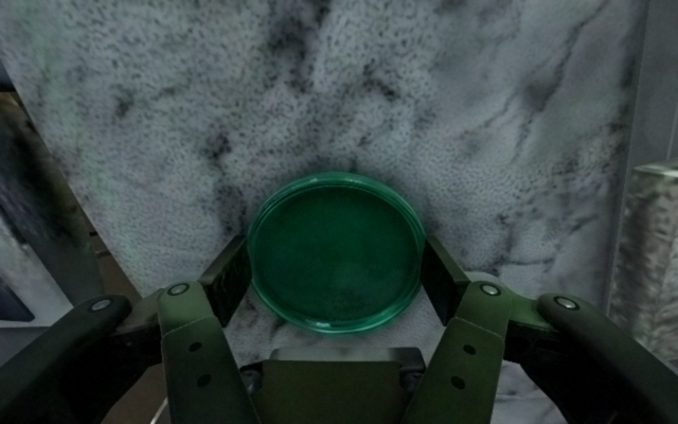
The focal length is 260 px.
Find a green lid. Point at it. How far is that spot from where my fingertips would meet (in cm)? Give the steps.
Where the fingertips would meet: pixel (336, 242), depth ≈ 13.4 cm
Green lid: pixel (336, 254), depth ≈ 12.1 cm
Ahead = object depth − fingertip depth = 12.1 − 13.4 = -1.3 cm
Right of the fingertips ≈ 0.0 cm
Down from the fingertips ≈ 0.5 cm
Total distance = √(ahead² + right² + down²) = √((-1.3)² + 0.0² + 0.5²) = 1.4 cm
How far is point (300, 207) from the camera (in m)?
0.11
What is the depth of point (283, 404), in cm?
5.0
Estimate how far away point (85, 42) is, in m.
0.10
